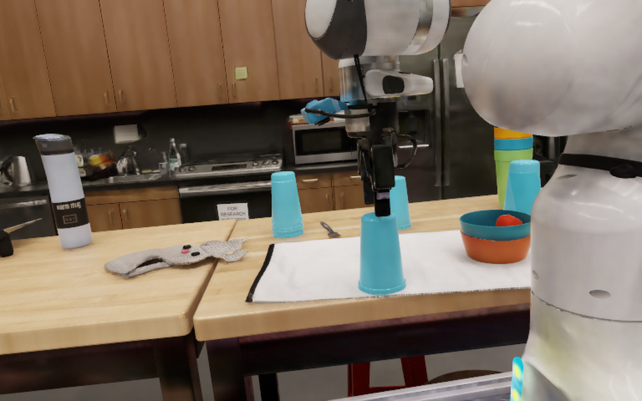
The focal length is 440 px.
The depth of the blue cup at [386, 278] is 0.65 m.
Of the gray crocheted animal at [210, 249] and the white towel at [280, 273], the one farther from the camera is the gray crocheted animal.
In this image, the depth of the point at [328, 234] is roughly 1.00 m.
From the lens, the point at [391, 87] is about 0.58 m away.
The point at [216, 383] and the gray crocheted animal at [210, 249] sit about 0.33 m from each other.
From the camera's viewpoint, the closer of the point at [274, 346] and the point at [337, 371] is the point at [274, 346].
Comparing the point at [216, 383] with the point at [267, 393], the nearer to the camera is the point at [216, 383].
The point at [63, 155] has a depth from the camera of 1.02 m.
